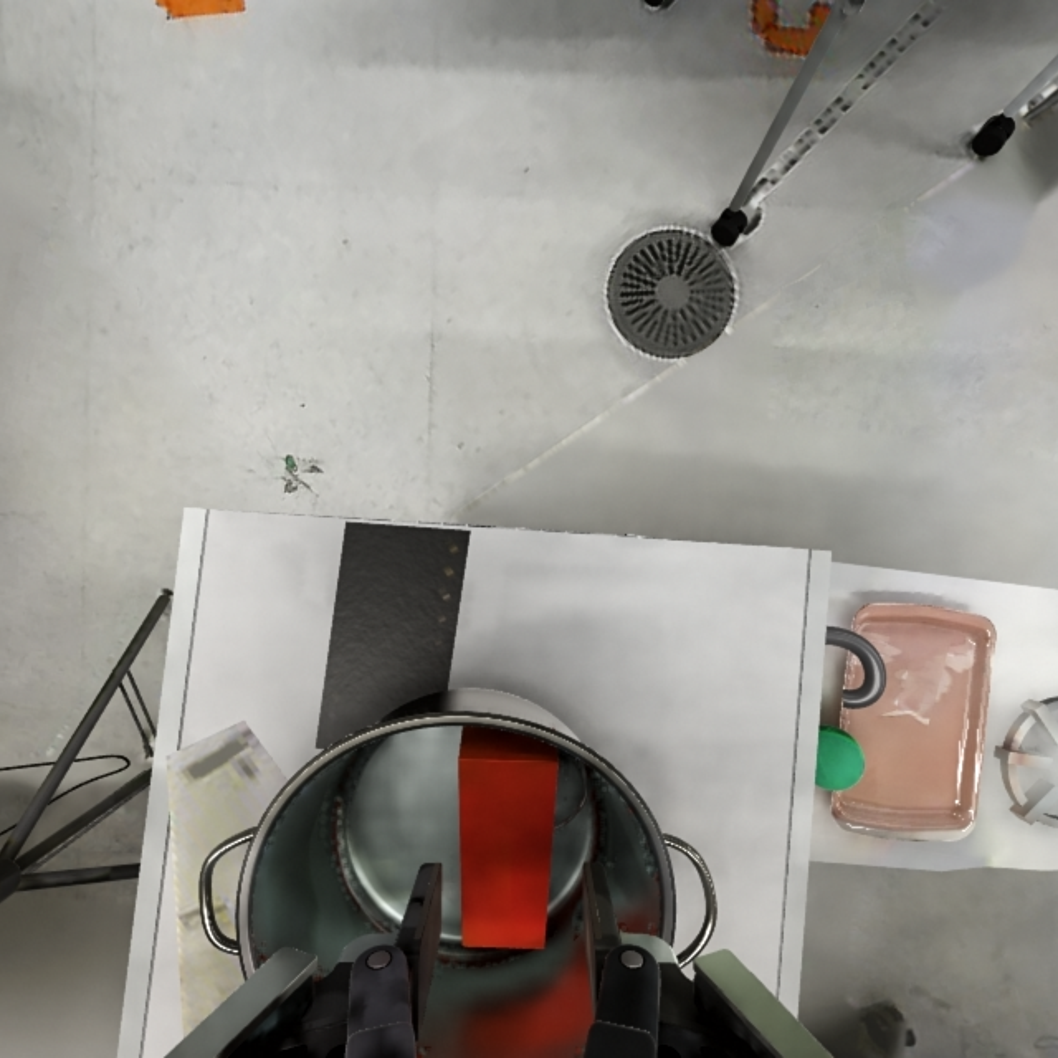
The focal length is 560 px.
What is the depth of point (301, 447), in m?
1.043
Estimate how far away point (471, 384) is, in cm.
105.4
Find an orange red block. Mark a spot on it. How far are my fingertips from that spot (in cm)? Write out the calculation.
Where the fingertips would meet: at (512, 892), depth ≈ 16.9 cm
Orange red block: at (501, 814), depth ≈ 17.1 cm
Ahead = object depth - fingertip depth = 17.1 - 16.9 = 0.2 cm
Right of the fingertips ≈ -0.3 cm
Down from the fingertips ≈ -2.3 cm
Total distance = √(ahead² + right² + down²) = √(0.2² + (-0.3)² + (-2.3)²) = 2.3 cm
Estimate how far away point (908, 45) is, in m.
1.080
